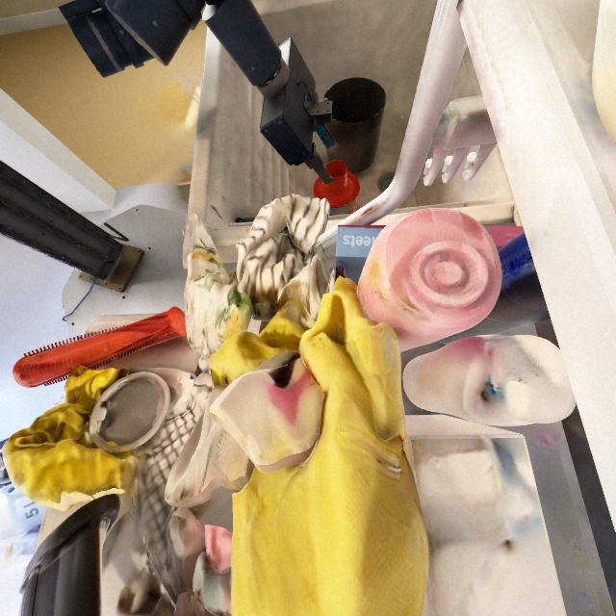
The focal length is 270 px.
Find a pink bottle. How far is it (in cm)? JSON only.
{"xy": [392, 261], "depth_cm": 12.6}
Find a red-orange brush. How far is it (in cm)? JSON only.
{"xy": [38, 364], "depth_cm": 36.4}
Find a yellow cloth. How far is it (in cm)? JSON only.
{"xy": [54, 467], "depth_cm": 28.2}
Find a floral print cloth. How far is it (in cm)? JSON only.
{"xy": [206, 287], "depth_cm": 27.0}
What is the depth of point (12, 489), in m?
0.98
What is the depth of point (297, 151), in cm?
41.3
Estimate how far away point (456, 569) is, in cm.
14.1
